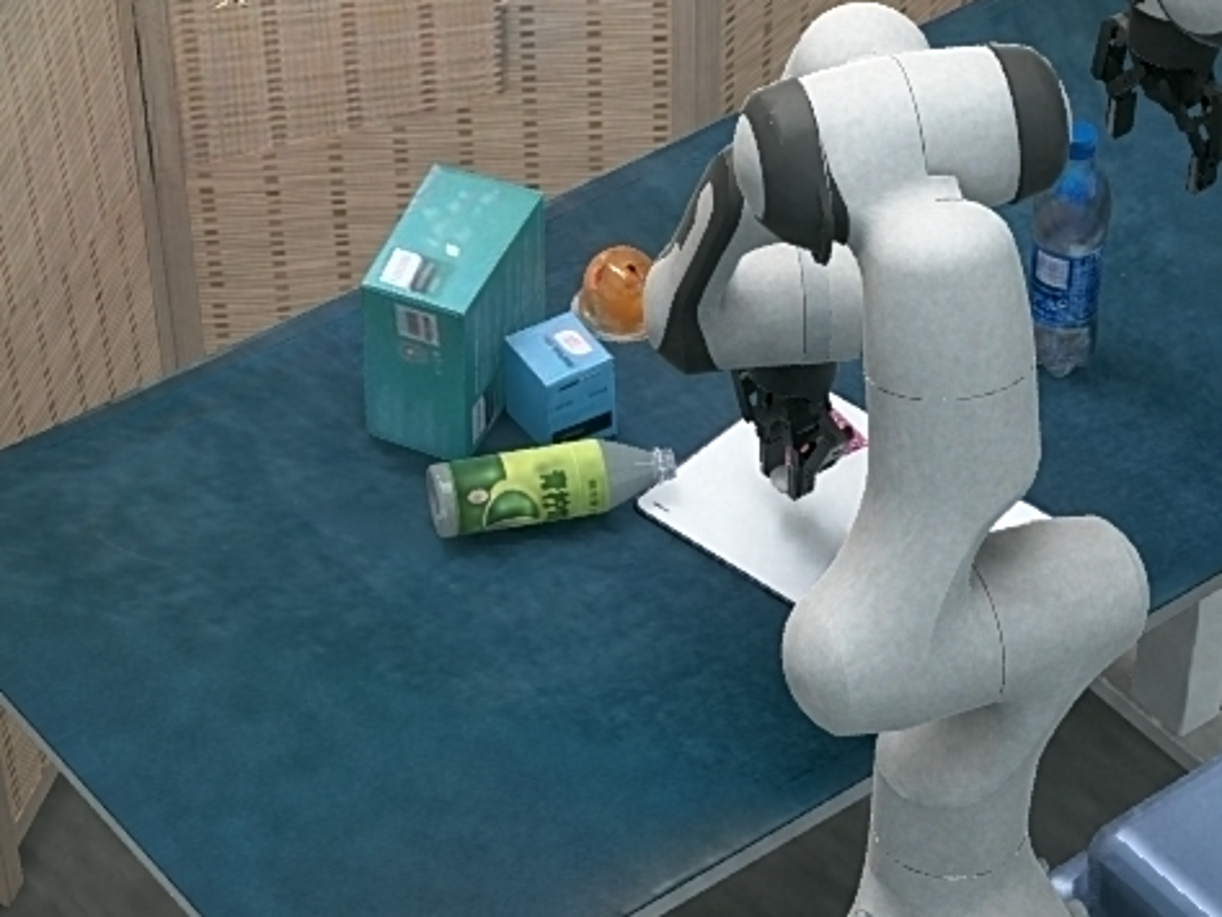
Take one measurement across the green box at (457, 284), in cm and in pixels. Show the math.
True size ≈ 23.7 cm
Edge pixels: (406, 446), (492, 178)
Size in pixels = √((492 − 406)² + (446 − 178)²) = 281 px
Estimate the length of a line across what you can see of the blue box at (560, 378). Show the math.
True size ≈ 9.5 cm
Edge pixels: (506, 382), (614, 376)
Size in pixels = √((614 − 506)² + (382 − 376)²) = 108 px
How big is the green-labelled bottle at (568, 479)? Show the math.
True size ≈ 20.3 cm
Edge pixels: (429, 502), (673, 462)
Size in pixels = √((673 − 429)² + (502 − 462)²) = 247 px
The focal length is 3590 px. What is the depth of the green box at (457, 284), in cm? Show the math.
Depth = focal length × true size / size in pixels = 3590 × 23.7 / 281 = 302.8 cm
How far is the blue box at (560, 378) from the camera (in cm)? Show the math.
Depth = focal length × true size / size in pixels = 3590 × 9.5 / 108 = 315.8 cm
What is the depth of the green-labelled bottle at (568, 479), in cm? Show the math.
Depth = focal length × true size / size in pixels = 3590 × 20.3 / 247 = 295.0 cm
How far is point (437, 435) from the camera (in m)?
2.996
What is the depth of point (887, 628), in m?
2.312
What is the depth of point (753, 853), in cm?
272.6
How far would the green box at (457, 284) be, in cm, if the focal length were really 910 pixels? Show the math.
Depth = focal length × true size / size in pixels = 910 × 23.7 / 281 = 76.8 cm
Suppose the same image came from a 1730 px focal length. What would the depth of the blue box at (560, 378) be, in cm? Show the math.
Depth = focal length × true size / size in pixels = 1730 × 9.5 / 108 = 152.2 cm
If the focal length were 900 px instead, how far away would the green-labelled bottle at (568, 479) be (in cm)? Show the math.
Depth = focal length × true size / size in pixels = 900 × 20.3 / 247 = 74.0 cm
